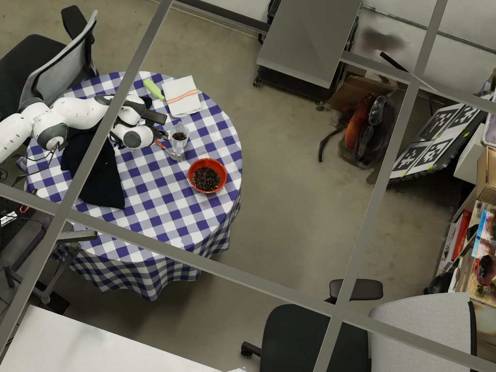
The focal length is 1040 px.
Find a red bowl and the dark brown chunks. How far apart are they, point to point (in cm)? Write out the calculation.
Red bowl: pixel (221, 170), depth ≈ 441.6 cm
Dark brown chunks: pixel (208, 185), depth ≈ 440.1 cm
Offset in the image plane ≈ 8.7 cm
Depth offset = 441.6 − 440.1 = 1.5 cm
Straight-line distance = √(offset in the image plane² + depth offset²) = √(8.7² + 1.5²) = 8.8 cm
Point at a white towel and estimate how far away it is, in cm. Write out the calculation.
Pixel: (181, 100)
Edge pixels: (166, 102), (197, 92)
Apparent size = √((197 − 166)² + (102 − 92)²) = 33 px
True size ≈ 14.1 cm
Depth = focal length × true size / apparent size = 1040 × 14.1 / 33 = 444.4 cm
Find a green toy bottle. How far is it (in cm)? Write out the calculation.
Pixel: (147, 84)
Edge pixels: (144, 80), (163, 100)
Apparent size = √((163 − 144)² + (100 − 80)²) = 28 px
True size ≈ 12.3 cm
Depth = focal length × true size / apparent size = 1040 × 12.3 / 28 = 456.9 cm
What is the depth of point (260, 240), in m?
5.136
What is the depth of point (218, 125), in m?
4.557
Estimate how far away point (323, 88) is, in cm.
533.8
